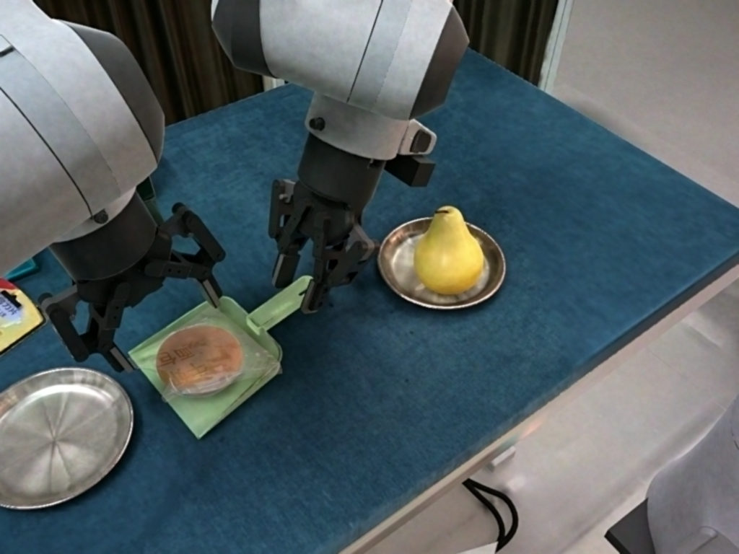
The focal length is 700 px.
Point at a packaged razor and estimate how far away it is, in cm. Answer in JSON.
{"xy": [27, 318], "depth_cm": 71.0}
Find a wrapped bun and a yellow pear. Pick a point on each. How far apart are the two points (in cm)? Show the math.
Wrapped bun: pixel (223, 359), depth ≈ 62.5 cm
Yellow pear: pixel (451, 265), depth ≈ 70.8 cm
Offset in the image plane ≈ 22.8 cm
Depth offset = 70.8 - 62.5 = 8.3 cm
Distance = sqrt(offset in the image plane^2 + depth offset^2) = sqrt(22.8^2 + 8.3^2) = 24.3 cm
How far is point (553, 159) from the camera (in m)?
0.917
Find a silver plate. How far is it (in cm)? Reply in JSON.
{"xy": [88, 428], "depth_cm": 62.8}
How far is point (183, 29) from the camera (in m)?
1.113
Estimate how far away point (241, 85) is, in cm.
127.8
